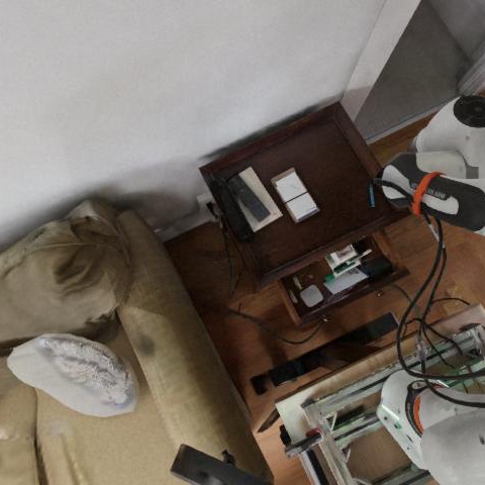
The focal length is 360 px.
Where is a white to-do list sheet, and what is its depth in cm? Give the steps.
Position in the image: (355, 274)
Edges: (328, 289), (363, 271)
Apparent span = √((363 - 328)² + (289 - 271)²) = 39 px
Actual span ≈ 12.6 cm
Depth = focal length · actual span / apparent span = 360 · 12.6 / 39 = 116.3 cm
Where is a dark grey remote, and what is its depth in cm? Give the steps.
Position in the image: (241, 193)
Edges: (231, 176), (265, 218)
Apparent span = √((265 - 231)² + (218 - 176)²) = 54 px
Actual span ≈ 17.2 cm
Depth = focal length · actual span / apparent span = 360 · 17.2 / 54 = 114.7 cm
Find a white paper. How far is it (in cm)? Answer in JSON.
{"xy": [291, 187], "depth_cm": 111.3}
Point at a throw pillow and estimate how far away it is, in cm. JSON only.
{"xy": [96, 368], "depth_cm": 93.4}
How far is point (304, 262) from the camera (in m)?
1.060
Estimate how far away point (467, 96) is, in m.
0.604
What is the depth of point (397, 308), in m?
1.659
